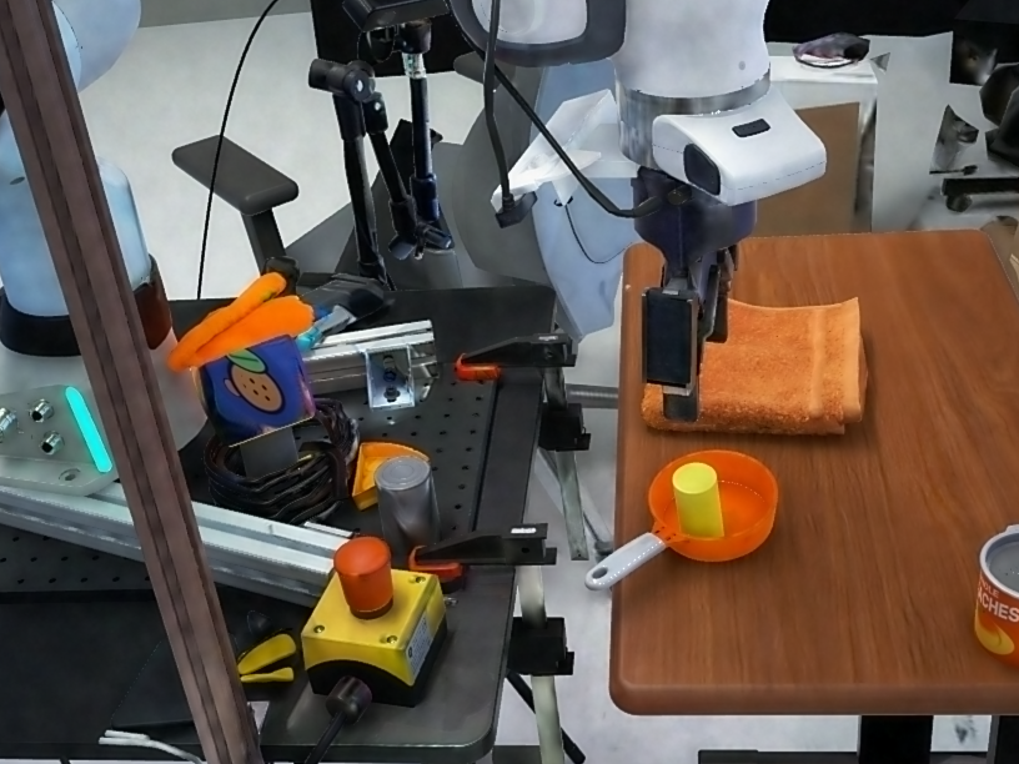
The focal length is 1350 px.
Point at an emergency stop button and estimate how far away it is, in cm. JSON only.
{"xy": [359, 643], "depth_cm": 88.0}
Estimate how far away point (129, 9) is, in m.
1.017
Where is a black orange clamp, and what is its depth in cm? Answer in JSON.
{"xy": [541, 351], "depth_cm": 120.1}
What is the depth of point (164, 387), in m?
1.077
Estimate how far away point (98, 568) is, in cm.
103.8
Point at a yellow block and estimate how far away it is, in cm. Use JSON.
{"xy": [707, 516], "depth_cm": 90.9}
